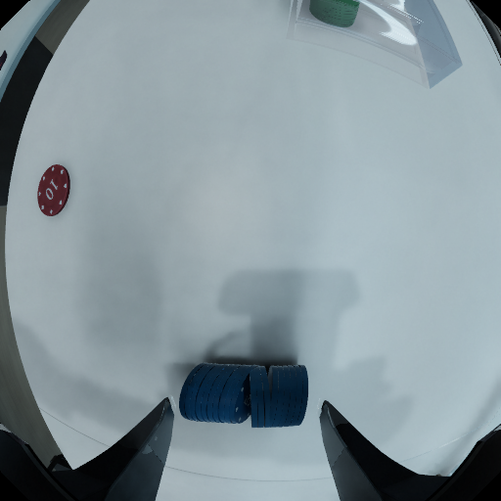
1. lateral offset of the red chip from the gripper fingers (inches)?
It comes to 5.6 in left.
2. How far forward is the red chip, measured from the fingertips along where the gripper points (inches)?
2.3 in from the fingertips.
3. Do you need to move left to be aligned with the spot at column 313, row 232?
no
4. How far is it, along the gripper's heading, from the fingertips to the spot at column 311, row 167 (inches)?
Something like 2.4 in.
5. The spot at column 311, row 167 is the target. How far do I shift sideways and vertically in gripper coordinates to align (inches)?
It's 1.4 in right and 4.5 in up in the gripper's frame.
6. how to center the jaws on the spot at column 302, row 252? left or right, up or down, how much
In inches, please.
Just 1.2 in right and 2.6 in up.
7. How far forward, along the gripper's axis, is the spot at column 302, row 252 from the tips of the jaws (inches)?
I'd say 2.1 in.
